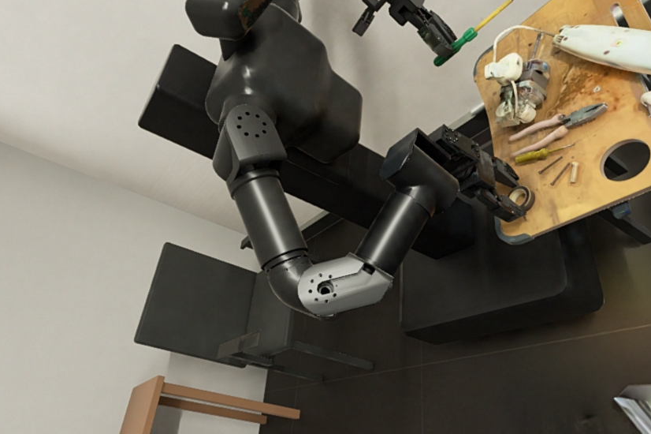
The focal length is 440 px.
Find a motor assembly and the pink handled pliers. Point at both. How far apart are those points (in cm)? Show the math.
Motor assembly: pixel (515, 73), depth ≈ 95.1 cm
Pink handled pliers: pixel (574, 121), depth ≈ 87.4 cm
Gap across the image ≈ 14.2 cm
Depth gap = 95.1 − 87.4 = 7.7 cm
Total distance = √(gap across the image² + depth gap²) = √(14.2² + 7.7²) = 16.2 cm
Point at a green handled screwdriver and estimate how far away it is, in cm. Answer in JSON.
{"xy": [437, 60], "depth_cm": 103.4}
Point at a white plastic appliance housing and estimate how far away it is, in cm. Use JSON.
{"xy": [604, 48], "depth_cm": 84.7}
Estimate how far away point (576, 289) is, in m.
1.05
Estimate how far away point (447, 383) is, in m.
1.54
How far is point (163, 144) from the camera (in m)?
2.24
